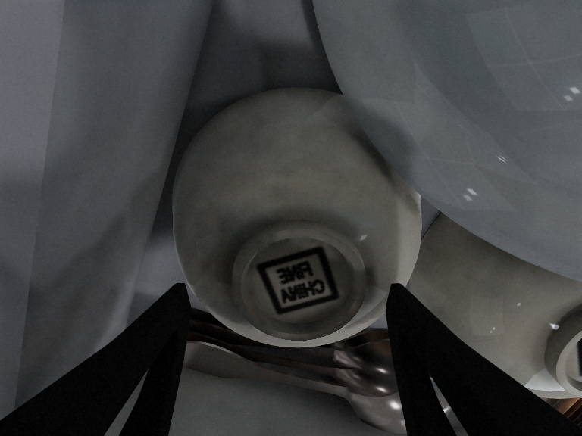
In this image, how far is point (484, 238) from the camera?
4.29 inches

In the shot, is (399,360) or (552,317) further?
(552,317)

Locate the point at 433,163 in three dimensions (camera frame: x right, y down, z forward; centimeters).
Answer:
(4.3, -1.6, 10.6)

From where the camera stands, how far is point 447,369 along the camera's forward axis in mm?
77

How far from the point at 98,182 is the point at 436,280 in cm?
14.4

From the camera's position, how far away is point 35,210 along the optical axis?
0.067 meters

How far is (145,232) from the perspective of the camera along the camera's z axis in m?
0.160

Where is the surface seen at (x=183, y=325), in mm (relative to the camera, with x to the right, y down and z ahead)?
(-35, 35, 115)

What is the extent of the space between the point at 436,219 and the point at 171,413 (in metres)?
0.137

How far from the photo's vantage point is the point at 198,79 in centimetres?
14.4

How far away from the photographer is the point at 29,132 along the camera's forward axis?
6.1cm

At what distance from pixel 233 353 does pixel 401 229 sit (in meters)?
0.119

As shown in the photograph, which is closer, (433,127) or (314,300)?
(433,127)

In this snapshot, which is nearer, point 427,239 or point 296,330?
point 296,330

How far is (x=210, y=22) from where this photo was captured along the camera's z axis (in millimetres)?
135

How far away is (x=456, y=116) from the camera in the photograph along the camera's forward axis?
97mm

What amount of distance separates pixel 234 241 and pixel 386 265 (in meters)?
0.054

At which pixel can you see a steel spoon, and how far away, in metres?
(345, 375), 0.197 metres
